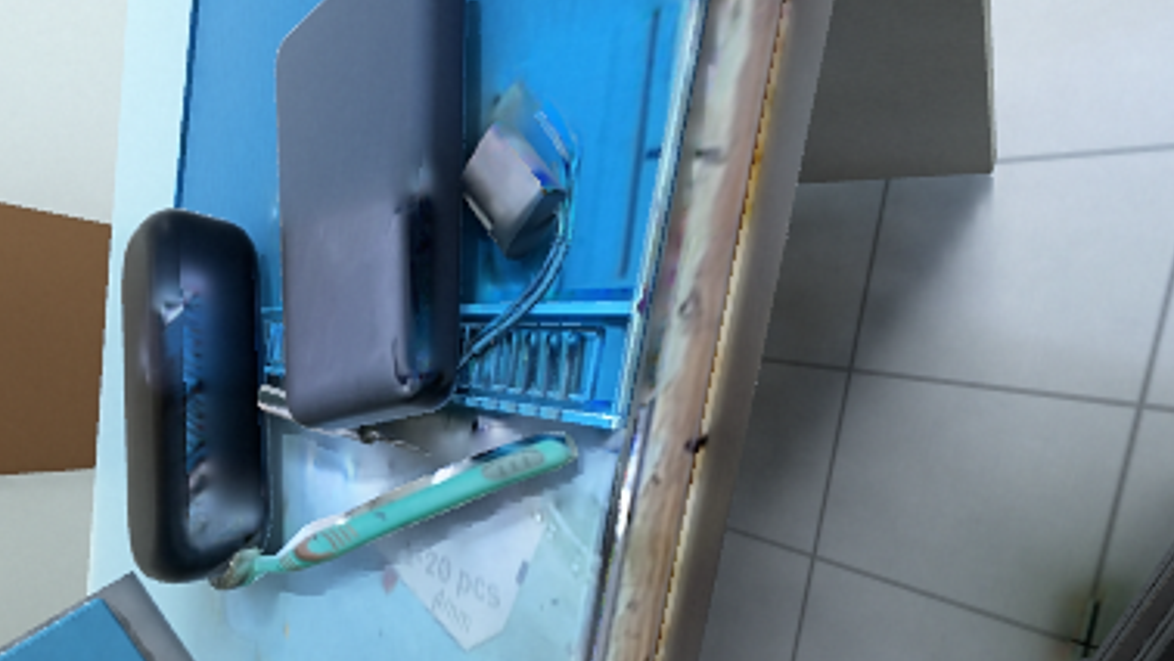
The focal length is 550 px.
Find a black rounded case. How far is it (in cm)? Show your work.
Pixel: (191, 408)
Edge pixels: (187, 211), (202, 579)
Apparent size = √((202 − 187)² + (579 − 211)²) = 368 px
Real size ≈ 13.9 cm
Depth = focal length × real size ÷ apparent size = 550 × 13.9 ÷ 368 = 20.8 cm
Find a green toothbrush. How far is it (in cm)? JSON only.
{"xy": [510, 457], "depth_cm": 13.2}
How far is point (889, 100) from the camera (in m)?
0.596
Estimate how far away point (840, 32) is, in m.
0.493
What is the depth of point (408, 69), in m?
0.136
